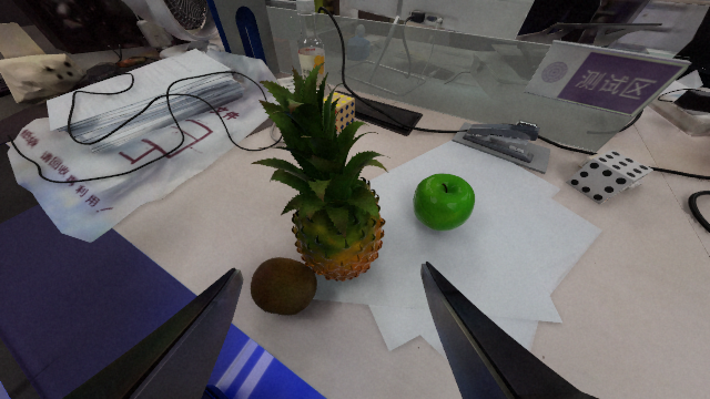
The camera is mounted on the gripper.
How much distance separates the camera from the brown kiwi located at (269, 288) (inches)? 8.2 in
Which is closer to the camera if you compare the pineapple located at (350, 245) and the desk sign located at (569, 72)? the pineapple
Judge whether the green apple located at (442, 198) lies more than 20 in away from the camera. no
